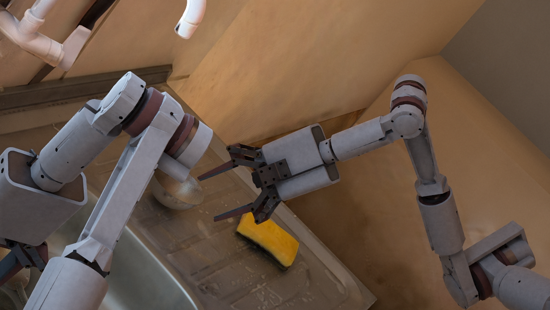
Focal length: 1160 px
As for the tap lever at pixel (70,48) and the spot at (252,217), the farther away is the spot at (252,217).
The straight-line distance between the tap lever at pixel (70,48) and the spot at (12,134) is 0.23 meters.
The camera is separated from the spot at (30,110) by 1.66 meters.
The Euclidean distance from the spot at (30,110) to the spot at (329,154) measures 0.44 meters.
